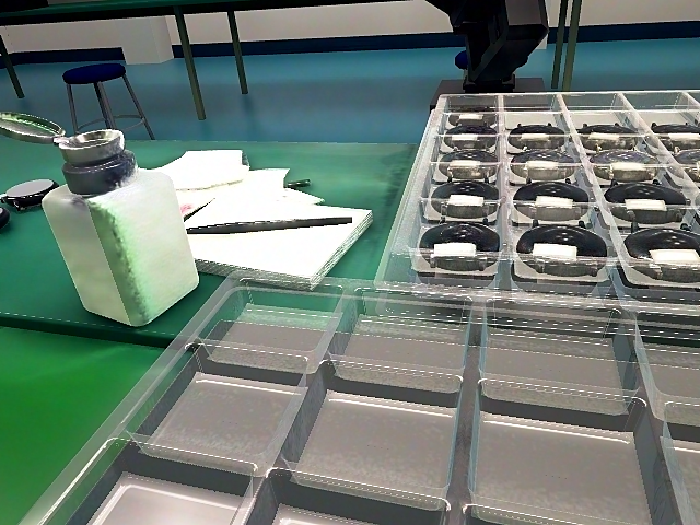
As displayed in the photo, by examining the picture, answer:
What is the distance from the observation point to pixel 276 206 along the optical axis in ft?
1.315

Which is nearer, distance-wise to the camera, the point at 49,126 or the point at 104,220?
the point at 104,220

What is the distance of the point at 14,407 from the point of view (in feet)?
0.863

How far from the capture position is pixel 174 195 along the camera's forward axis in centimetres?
29.6

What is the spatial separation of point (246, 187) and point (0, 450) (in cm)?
27.6

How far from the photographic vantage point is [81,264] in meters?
0.288

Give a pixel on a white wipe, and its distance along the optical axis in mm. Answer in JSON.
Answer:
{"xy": [189, 165], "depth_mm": 506}

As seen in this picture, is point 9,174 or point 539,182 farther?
point 9,174

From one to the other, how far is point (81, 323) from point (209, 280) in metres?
0.077

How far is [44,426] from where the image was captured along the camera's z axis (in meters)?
0.250

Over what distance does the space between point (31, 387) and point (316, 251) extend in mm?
174

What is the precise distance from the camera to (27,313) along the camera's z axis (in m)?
0.319

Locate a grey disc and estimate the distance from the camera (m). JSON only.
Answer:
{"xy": [28, 187], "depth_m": 0.472}

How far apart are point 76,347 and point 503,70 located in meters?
0.301

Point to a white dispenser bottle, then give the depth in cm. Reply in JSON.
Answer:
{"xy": [119, 230], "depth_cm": 26.8}

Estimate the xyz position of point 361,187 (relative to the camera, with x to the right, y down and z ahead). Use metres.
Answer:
(0.010, -0.063, 0.445)

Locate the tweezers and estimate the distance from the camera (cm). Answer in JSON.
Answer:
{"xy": [329, 221], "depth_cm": 36.3}

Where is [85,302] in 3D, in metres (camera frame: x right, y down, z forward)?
(-0.154, 0.023, 0.307)

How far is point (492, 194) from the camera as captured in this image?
333mm

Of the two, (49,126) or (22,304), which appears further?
(22,304)

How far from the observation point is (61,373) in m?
0.282
